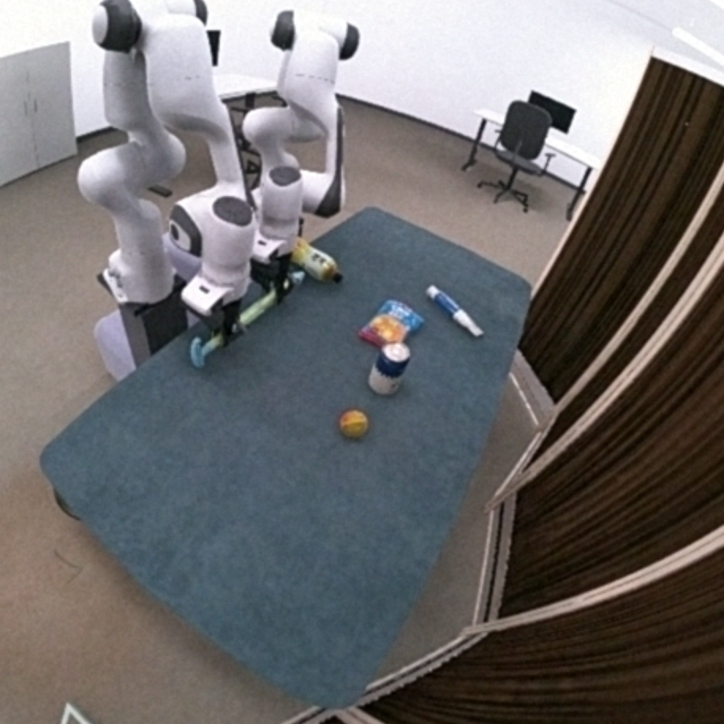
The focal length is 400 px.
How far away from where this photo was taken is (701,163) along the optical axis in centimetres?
82.9

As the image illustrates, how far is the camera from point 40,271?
5.816 feet

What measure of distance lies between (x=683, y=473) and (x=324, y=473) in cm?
69.4

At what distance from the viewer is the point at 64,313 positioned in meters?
1.635

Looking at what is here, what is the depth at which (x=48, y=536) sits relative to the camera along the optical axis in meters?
1.000

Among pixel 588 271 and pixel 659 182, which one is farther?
pixel 588 271

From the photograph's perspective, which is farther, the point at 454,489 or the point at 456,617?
the point at 456,617

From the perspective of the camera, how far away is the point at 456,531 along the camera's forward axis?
141.2 centimetres

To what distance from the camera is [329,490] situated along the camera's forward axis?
0.697 metres

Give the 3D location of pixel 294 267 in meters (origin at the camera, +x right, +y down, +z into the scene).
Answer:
(-0.193, -0.269, 1.106)

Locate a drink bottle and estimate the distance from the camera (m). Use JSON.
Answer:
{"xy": [326, 264], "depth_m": 1.040}

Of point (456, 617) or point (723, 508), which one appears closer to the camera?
point (723, 508)

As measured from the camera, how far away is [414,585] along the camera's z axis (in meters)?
0.607

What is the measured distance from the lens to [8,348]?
140.3 cm

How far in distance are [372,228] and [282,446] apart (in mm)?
906

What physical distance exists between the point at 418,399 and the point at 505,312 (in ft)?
1.634

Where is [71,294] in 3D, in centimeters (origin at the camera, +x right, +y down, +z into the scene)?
(-157.3, -32.2, 172.8)

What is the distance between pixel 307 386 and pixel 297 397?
0.037m
